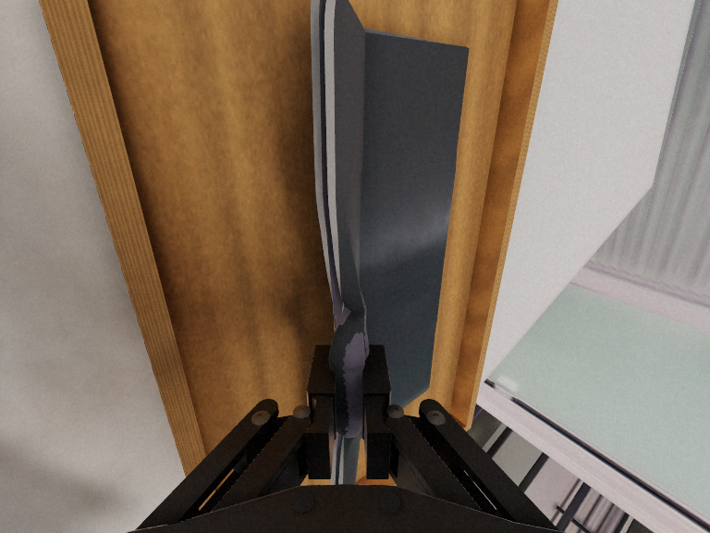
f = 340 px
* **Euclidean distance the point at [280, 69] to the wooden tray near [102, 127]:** 2.3 inches
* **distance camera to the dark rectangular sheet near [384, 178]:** 6.0 inches
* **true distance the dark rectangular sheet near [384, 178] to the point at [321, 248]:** 1.7 inches
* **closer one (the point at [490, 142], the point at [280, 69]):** The point at [280, 69]
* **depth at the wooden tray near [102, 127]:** 3.1 inches
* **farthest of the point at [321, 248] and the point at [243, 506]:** The point at [321, 248]
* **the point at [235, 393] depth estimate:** 5.9 inches
